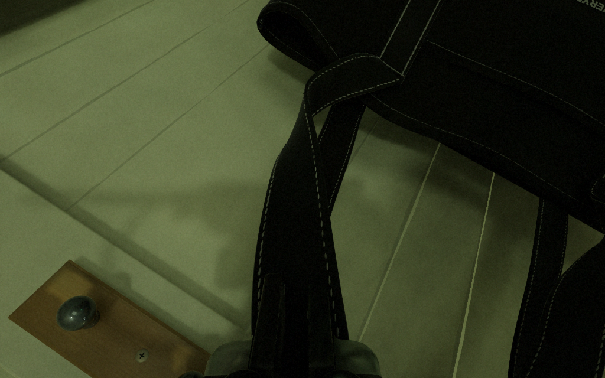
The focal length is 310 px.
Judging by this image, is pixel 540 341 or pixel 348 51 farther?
pixel 348 51

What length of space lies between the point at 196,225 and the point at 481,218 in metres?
0.307

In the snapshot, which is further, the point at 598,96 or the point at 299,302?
the point at 598,96

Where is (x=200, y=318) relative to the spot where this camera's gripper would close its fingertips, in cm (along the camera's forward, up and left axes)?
(10.6, -5.3, 7.0)

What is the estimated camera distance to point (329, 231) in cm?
11.4

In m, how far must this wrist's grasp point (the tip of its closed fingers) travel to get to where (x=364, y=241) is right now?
0.201

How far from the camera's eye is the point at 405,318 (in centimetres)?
27.8

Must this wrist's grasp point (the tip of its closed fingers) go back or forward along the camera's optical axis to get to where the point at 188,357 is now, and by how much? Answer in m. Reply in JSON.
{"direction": "forward", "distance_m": 0.083}

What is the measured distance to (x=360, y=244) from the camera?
12.04 inches

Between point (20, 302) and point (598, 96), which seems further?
point (598, 96)

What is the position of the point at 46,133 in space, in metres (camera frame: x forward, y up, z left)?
(0.292, 0.052, 0.238)

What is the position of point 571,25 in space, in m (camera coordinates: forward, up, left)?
(0.291, 0.151, -0.248)

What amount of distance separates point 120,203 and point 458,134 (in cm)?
30.4

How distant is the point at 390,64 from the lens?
266mm

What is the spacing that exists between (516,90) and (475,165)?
0.128m

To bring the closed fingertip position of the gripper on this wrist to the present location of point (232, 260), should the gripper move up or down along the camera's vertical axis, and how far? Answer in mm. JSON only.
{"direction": "down", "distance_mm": 22}

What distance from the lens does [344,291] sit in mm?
279

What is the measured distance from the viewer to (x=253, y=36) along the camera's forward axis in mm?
435

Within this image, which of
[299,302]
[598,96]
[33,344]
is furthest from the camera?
[598,96]

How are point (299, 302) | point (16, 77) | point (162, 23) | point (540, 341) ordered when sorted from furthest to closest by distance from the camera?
point (162, 23), point (16, 77), point (540, 341), point (299, 302)

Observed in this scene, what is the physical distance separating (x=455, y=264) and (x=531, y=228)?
0.414 ft

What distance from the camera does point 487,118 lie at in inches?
11.27

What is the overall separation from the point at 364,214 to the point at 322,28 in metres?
0.179

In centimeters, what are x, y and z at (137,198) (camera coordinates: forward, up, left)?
(28.0, -0.9, 14.7)

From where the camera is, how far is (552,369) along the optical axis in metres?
0.164

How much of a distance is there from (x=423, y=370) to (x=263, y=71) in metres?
0.364

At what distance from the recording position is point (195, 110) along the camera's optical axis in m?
0.346
